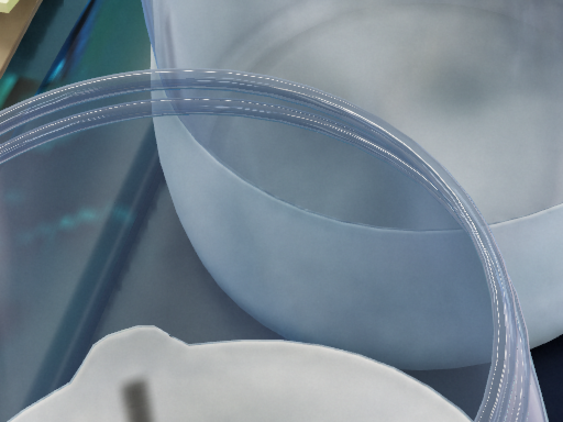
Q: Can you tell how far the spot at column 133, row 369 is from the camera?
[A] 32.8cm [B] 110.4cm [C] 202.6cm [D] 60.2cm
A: [D] 60.2cm
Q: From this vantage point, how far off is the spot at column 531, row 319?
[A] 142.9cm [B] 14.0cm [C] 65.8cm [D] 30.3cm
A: [C] 65.8cm
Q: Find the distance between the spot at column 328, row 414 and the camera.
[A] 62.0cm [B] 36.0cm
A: [A] 62.0cm
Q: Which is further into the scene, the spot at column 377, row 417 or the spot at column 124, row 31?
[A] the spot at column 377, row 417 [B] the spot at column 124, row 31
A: [B] the spot at column 124, row 31
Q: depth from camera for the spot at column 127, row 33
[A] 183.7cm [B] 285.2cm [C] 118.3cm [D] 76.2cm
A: [D] 76.2cm
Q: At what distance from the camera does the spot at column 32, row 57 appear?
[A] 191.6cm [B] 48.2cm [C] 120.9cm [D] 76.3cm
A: [D] 76.3cm
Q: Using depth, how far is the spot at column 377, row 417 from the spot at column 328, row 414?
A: 1.6cm
